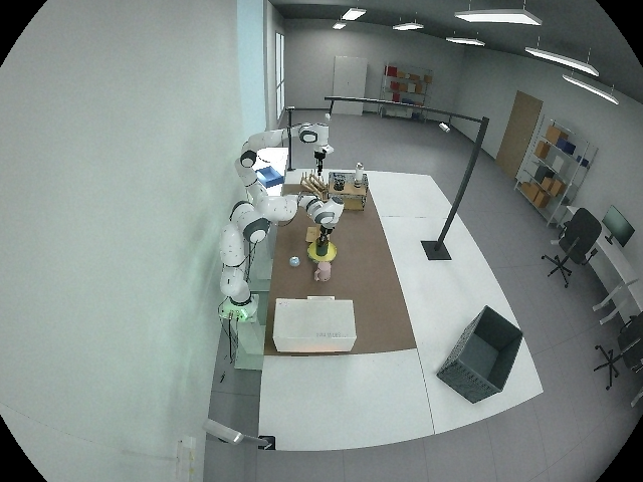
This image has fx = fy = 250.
farther item, the point at (316, 433) vs the point at (342, 388) = point at (342, 388)
the dark storage container at (480, 348)–the point at (323, 329) distance (metres) = 0.9
greater camera distance (the point at (323, 329), the point at (322, 187)) = point at (322, 187)
real distance the point at (342, 277) to the point at (199, 191) (metres) = 1.1
the point at (342, 388) → the point at (322, 187) length (metres) = 1.7
the dark storage container at (480, 348) distance to camera (metres) = 1.1
the point at (199, 191) depth (metres) = 1.6
